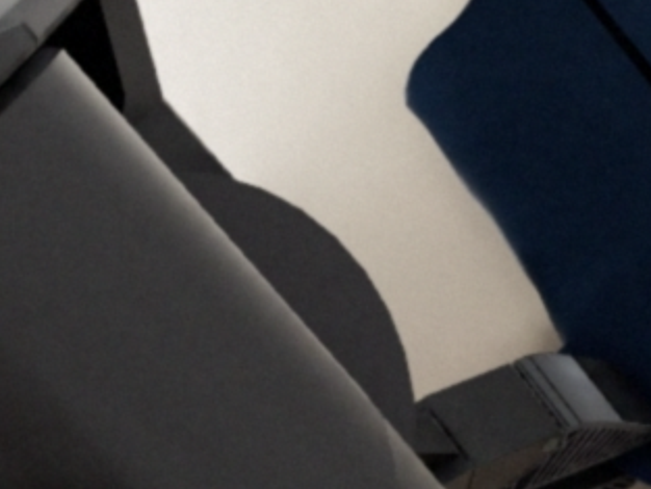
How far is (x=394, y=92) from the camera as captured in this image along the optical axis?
96.4 cm

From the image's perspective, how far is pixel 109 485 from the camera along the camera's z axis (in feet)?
1.208

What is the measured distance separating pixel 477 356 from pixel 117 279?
54.3 centimetres

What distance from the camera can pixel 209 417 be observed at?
14.75 inches

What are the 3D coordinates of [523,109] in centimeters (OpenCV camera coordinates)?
(5.9, -4.0, 87.8)

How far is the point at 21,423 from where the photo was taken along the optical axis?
0.366 meters

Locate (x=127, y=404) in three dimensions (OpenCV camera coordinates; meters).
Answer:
(-0.025, 0.020, 0.370)

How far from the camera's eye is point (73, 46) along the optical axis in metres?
0.479

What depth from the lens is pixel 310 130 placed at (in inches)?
38.22

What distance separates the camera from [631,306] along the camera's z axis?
0.840 m

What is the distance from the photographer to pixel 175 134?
0.488 metres

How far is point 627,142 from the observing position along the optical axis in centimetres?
85.2

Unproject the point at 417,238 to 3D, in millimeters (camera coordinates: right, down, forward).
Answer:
(29, -2, 937)

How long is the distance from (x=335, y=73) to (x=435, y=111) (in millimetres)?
83
